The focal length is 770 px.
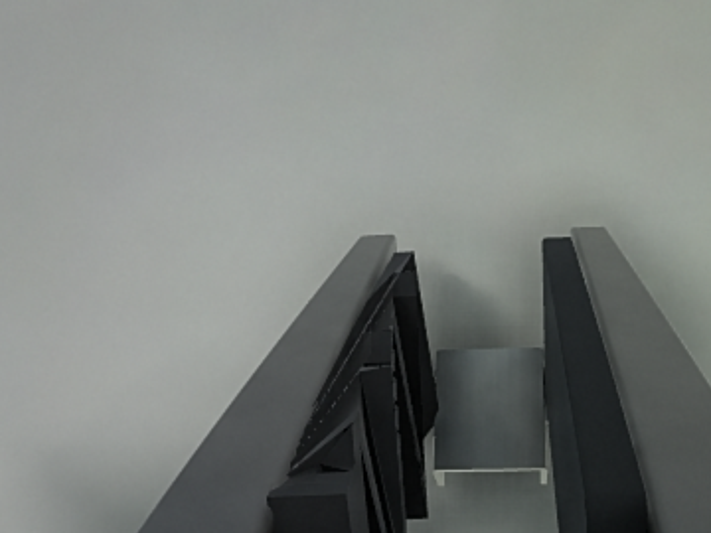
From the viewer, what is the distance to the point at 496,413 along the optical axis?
80 millimetres

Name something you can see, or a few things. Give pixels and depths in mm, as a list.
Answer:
- grey staple strip (474, 385): 82 mm

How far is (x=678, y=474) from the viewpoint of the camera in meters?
0.03

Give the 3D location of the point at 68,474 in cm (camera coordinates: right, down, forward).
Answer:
(-4.9, 3.3, 12.0)

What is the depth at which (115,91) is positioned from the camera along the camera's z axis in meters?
0.13

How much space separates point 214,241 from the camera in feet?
0.39

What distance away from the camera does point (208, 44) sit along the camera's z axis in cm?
12.6

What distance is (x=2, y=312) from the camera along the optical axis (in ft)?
0.42

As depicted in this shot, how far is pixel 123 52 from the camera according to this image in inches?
5.14

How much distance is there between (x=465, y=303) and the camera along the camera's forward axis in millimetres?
107

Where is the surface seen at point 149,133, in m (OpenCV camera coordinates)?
(-0.035, -0.023, 0.126)
